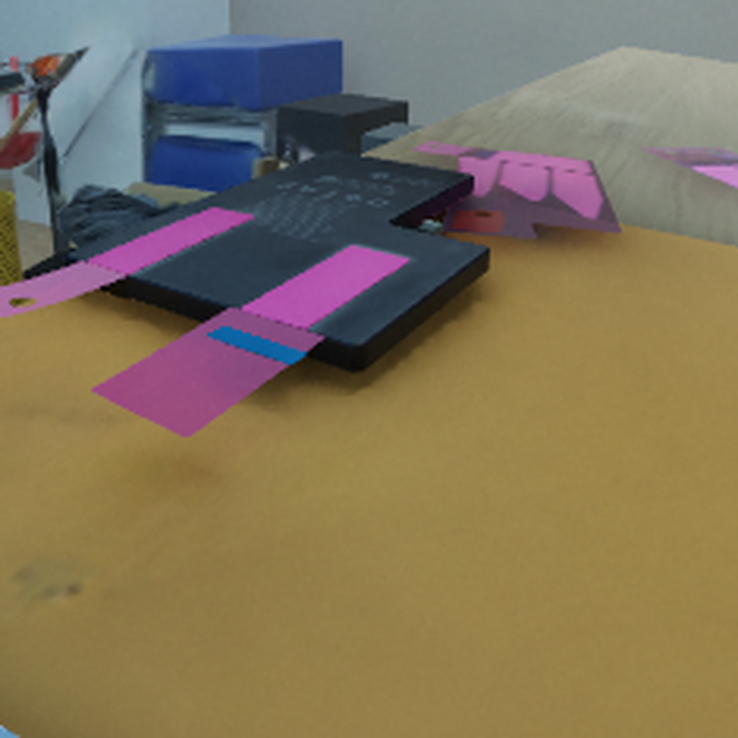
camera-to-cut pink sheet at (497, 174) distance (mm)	203
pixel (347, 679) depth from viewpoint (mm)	63
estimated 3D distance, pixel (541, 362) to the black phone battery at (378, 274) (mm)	30
